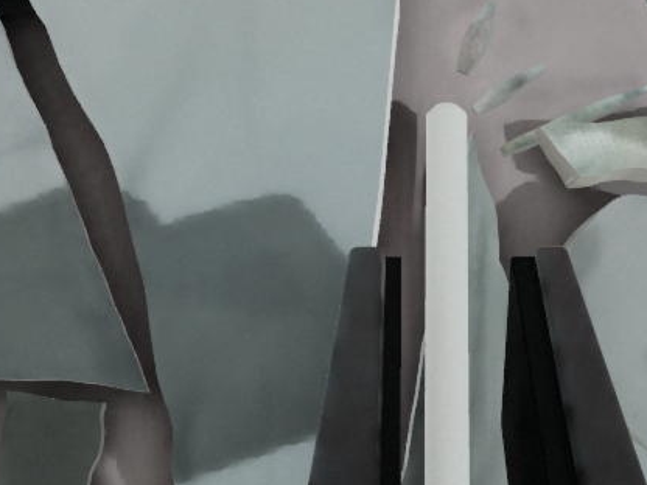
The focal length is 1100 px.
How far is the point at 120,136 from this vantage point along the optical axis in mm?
183

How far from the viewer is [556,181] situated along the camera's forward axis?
0.635ft

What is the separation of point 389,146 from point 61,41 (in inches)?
2.31

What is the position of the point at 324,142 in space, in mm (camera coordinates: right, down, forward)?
(0, -16, 177)

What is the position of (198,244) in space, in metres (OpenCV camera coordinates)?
(-0.020, 0.000, 0.180)

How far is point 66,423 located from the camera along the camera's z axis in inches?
7.20

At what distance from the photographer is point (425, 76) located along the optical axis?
0.656ft

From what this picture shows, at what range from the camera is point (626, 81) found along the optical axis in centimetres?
19.7

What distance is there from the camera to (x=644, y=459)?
171mm

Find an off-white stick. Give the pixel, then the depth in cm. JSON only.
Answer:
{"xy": [453, 271], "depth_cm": 17.8}

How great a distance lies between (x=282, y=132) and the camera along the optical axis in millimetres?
179

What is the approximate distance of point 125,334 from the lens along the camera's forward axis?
0.608 ft
